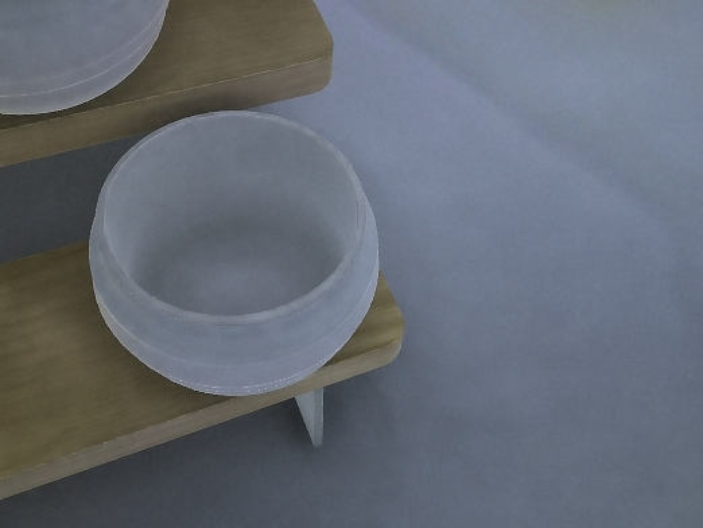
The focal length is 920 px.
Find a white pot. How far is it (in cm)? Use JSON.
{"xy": [245, 301], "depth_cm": 22.0}
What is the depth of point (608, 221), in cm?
31.6
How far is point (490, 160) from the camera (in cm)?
32.5
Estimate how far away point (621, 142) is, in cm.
33.6
